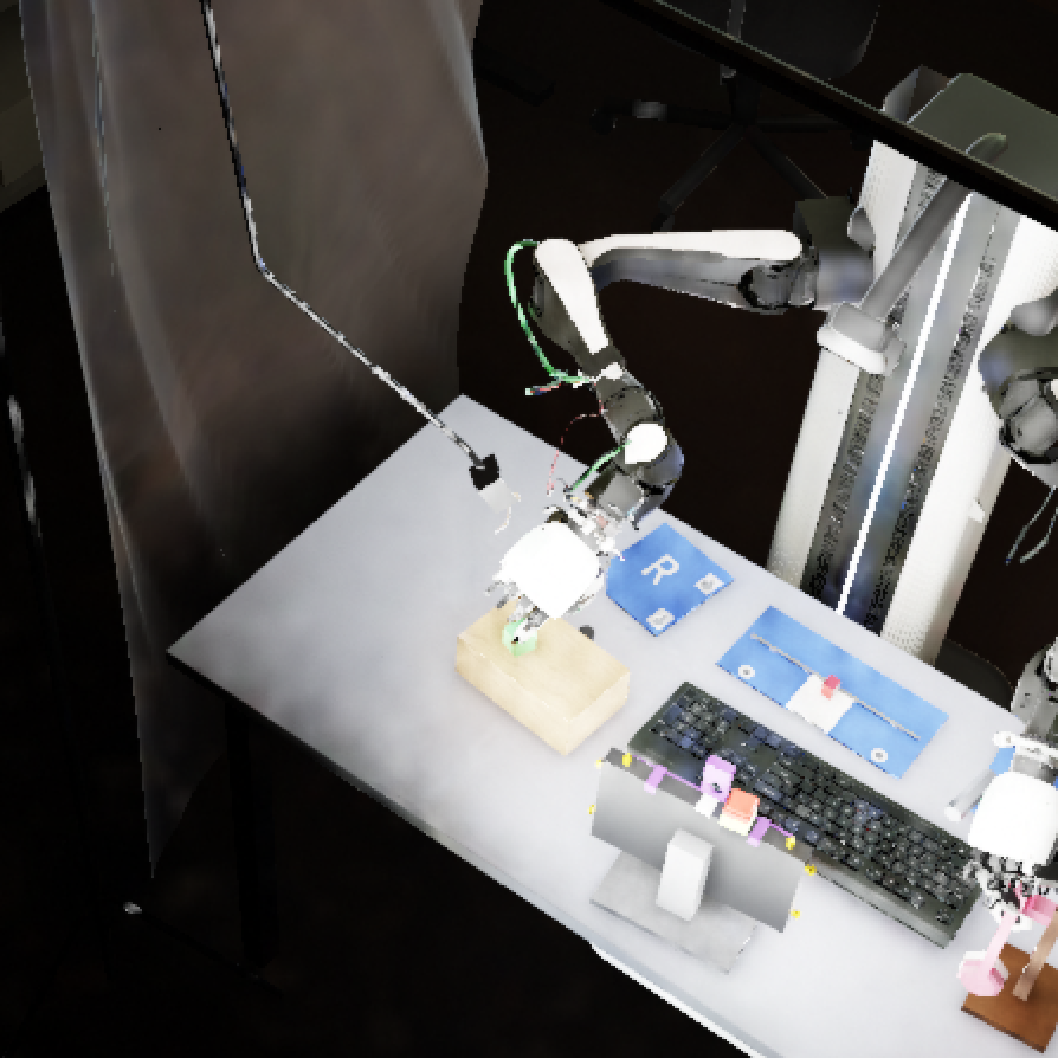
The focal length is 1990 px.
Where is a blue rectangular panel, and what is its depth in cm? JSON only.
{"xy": [801, 652], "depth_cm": 257.2}
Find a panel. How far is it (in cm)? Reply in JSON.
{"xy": [671, 590], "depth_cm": 260.8}
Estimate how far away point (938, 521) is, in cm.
263.9
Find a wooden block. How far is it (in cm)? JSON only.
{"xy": [559, 711], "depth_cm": 237.4}
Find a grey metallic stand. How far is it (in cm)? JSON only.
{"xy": [687, 886], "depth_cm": 223.1}
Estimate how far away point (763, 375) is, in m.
4.005
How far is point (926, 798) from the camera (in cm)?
245.4
